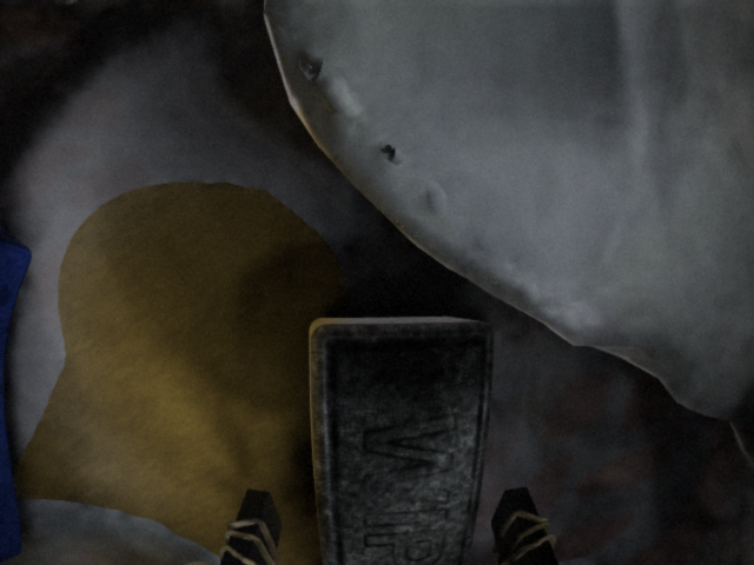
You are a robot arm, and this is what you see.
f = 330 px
Prompt: Report the spot at (227, 152)'s offset above or below the gripper's aim line in the gripper's frame. Use a full sentence.
Response: In the tool frame, the up-or-down offset from the tool line to the spot at (227, 152) is 10.4 centimetres up.

Prompt: Report the spot at (271, 179)'s offset above or below the gripper's aim line in the gripper's frame. Use a full sentence.
Response: In the tool frame, the up-or-down offset from the tool line to the spot at (271, 179) is 9.3 centimetres up.

Prompt: Report the spot at (179, 37)'s offset above or below the gripper's aim line in the gripper's frame. Use a full sentence.
Response: In the tool frame, the up-or-down offset from the tool line to the spot at (179, 37) is 15.5 centimetres up.

